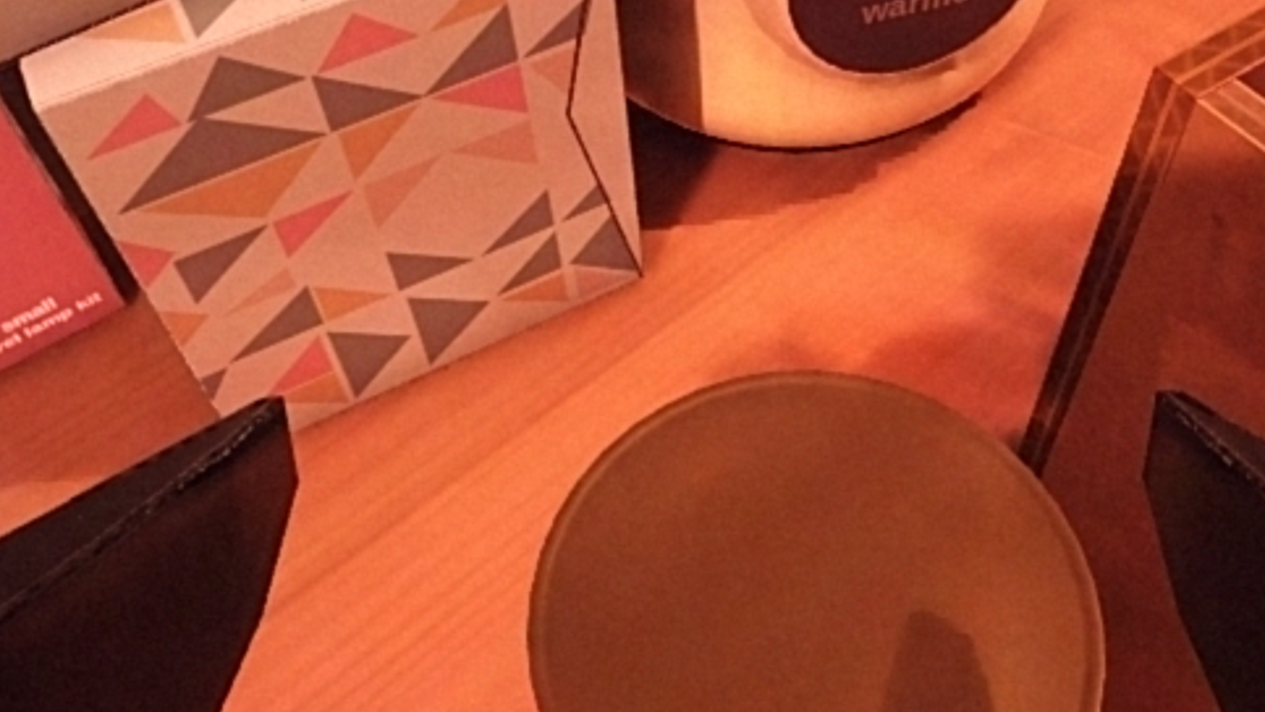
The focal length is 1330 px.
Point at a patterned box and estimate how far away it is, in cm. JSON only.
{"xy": [470, 150], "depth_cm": 28.7}
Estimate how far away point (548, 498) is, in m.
0.314
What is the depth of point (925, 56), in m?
0.326
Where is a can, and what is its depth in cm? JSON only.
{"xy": [763, 551], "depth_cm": 16.3}
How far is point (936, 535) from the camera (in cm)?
16.4
